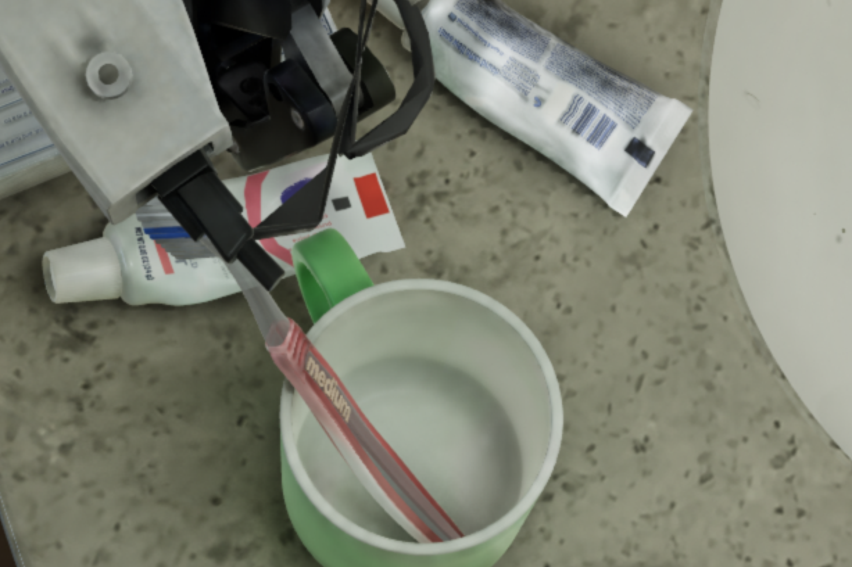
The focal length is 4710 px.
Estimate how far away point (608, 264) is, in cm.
137.0
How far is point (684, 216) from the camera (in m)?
1.38
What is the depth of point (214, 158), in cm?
136.6
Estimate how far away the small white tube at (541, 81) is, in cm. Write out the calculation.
True size: about 3.2 cm
Opposite edges: (509, 133), (567, 41)
Size in pixels = sqrt((567 - 509)^2 + (133 - 41)^2) = 109 px
Distance = focal length * true size / size in pixels = 4710 * 3.2 / 109 = 138.3 cm
